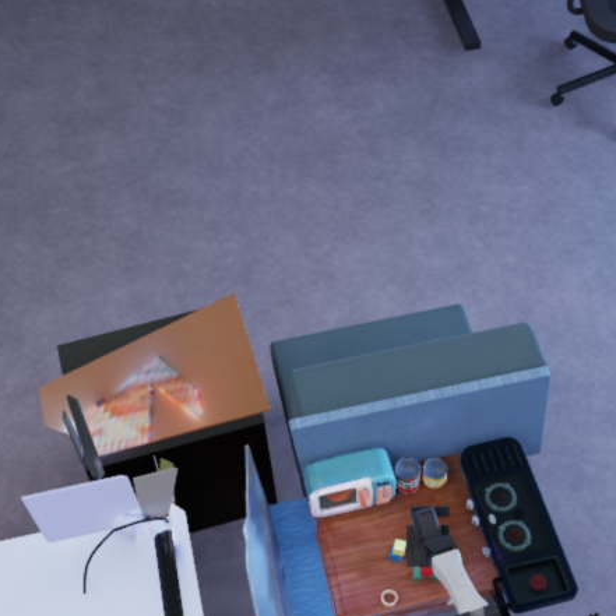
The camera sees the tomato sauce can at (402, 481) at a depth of 9.5 feet.
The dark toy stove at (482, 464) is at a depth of 9.6 feet.
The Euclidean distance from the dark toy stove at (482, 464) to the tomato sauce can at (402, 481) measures 0.7 feet.
